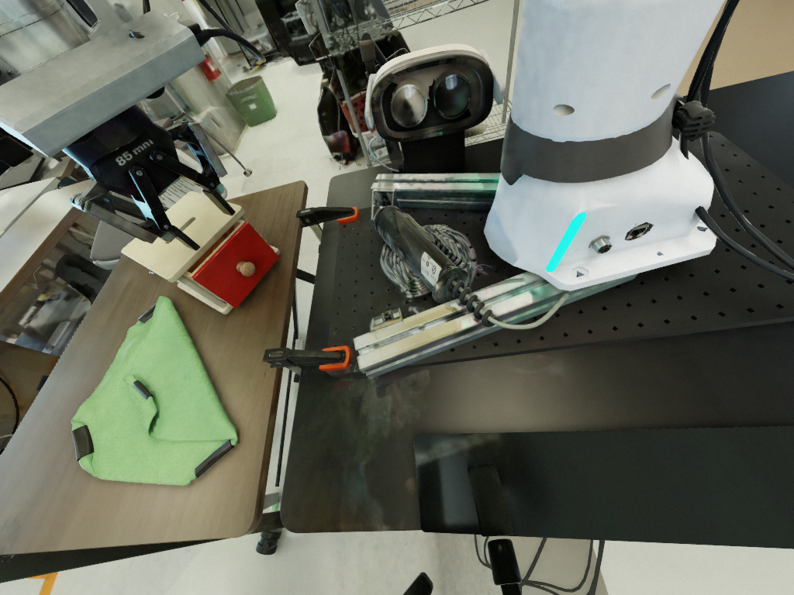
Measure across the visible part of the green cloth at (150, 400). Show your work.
True size ≈ 20.3 cm
Endpoints: (73, 439), (207, 373)
Apparent size = √((207 - 73)² + (439 - 373)²) = 149 px
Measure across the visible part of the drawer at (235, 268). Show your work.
True size ≈ 8.7 cm
Endpoints: (215, 248), (254, 287)
Apparent size = √((254 - 215)² + (287 - 248)²) = 55 px
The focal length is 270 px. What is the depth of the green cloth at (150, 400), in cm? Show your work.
Depth = focal length × true size / apparent size = 270 × 20.3 / 149 = 36.8 cm
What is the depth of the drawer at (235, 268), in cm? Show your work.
Depth = focal length × true size / apparent size = 270 × 8.7 / 55 = 42.7 cm
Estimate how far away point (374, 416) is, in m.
0.318
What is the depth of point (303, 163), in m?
2.058
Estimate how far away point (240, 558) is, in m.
0.874
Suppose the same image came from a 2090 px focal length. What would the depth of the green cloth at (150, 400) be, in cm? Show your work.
Depth = focal length × true size / apparent size = 2090 × 20.3 / 149 = 284.7 cm
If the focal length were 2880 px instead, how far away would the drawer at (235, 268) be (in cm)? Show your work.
Depth = focal length × true size / apparent size = 2880 × 8.7 / 55 = 455.6 cm
